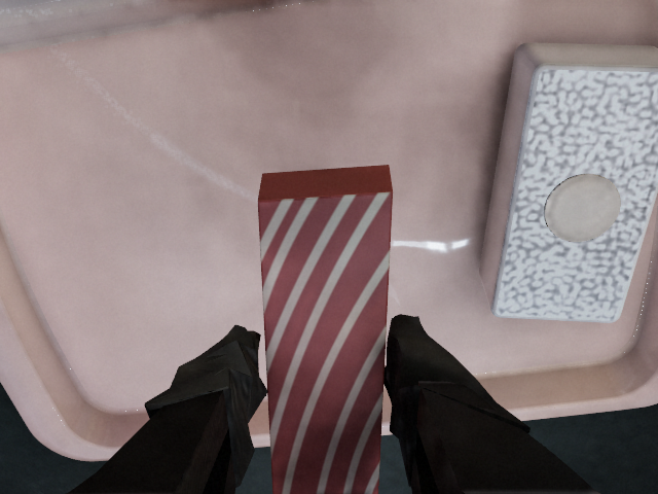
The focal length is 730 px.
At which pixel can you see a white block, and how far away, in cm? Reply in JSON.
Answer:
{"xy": [551, 180], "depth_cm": 18.4}

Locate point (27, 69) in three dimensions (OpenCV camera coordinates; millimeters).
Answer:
(-80, -47, 195)

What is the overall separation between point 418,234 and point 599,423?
10.1 centimetres

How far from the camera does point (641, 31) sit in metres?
0.188

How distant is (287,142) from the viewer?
20.4 centimetres

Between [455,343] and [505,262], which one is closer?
[505,262]

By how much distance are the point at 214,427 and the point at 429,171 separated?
0.358 ft

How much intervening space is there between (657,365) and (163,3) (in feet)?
0.583

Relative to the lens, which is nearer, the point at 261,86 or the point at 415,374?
the point at 415,374

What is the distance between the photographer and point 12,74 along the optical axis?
0.642 feet

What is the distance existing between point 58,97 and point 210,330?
0.084 metres

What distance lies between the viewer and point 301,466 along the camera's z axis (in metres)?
0.165

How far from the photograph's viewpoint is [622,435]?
0.843 feet

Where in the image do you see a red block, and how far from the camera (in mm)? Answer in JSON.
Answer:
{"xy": [337, 319], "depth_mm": 145}

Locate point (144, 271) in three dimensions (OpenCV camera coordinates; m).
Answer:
(-0.056, 0.007, 0.225)

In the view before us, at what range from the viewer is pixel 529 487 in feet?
0.334

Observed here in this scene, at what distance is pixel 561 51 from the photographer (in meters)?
0.180

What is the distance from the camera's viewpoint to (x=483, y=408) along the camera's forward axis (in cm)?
12.1

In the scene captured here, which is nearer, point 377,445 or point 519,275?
point 377,445
